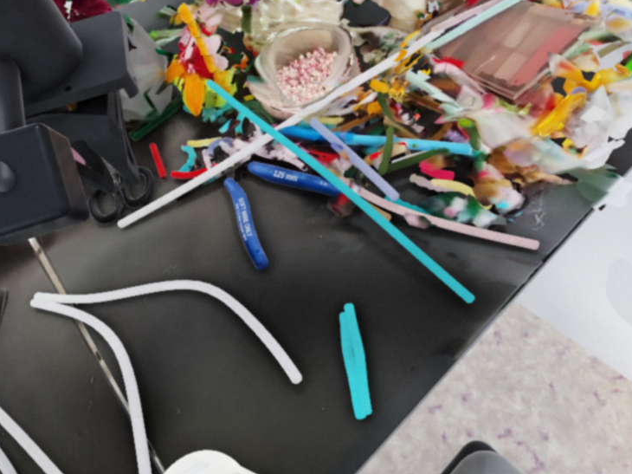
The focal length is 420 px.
Taking 100 mm as the threshold, is the curved white pipe cleaner at pixel <134, 402> beyond it from the camera? Return a boolean. Answer: true
Determine whether pixel <130, 120> is positioned at a distance of less than 200 mm from the camera. Return a boolean. Answer: false
From this vantage point, how far off is the eyeshadow palette at pixel <517, 74>? Answer: 275 mm
Checking: how far is the blue handled cutting pliers at pixel <251, 236> from my camera right now? Answer: 326 mm
From the camera's point of view, which is nearer: the long turquoise pipe cleaner at pixel <375, 214> or pixel <76, 95>? Answer: pixel <76, 95>
